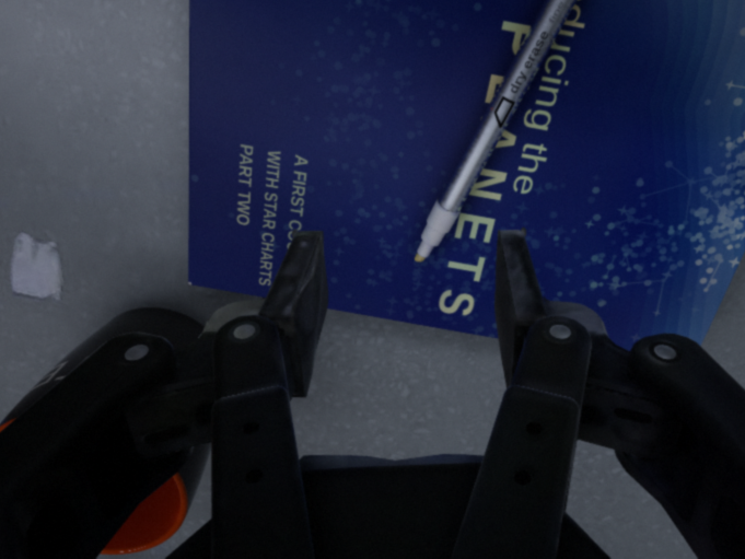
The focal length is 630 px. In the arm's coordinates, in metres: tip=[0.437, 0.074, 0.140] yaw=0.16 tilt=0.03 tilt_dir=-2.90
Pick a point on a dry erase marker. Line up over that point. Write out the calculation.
Dry erase marker: at (545, 38)
Going straight down, the gripper lands at: (426, 139)
Offset right in the image ≈ 0.042 m
Offset up in the image ≈ 0.042 m
Image right, in the arm's axes = (cos(yaw), sin(yaw)) = (cos(0.16), sin(0.16)) = (0.987, 0.159)
Image up, in the arm's axes = (-sin(yaw), cos(yaw)) = (-0.159, 0.987)
Move = offset right × image right + offset up × image up = 0.042 × (0.987, 0.159) + 0.042 × (-0.159, 0.987) = (0.035, 0.048) m
Goal = tip + move = (0.437, 0.074) + (0.035, 0.048) = (0.472, 0.122) m
Distance to move = √(0.035² + 0.048²) = 0.059 m
Lined up before the move (within 0.02 m)? 0.059 ≥ 0.02, so no
